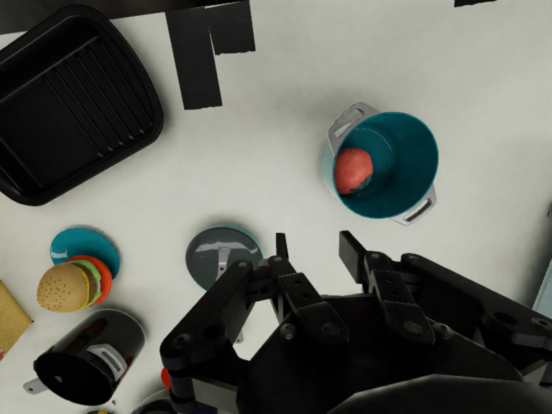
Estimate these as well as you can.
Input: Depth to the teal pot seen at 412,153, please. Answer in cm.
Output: 26.2
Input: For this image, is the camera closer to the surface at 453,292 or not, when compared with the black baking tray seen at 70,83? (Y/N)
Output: Y
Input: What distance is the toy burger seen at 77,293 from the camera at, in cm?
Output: 28.9
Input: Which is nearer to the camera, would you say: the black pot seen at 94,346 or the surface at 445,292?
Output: surface at 445,292
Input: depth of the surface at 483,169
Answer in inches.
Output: 12.3
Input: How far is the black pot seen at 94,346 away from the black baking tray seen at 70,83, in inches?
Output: 13.7
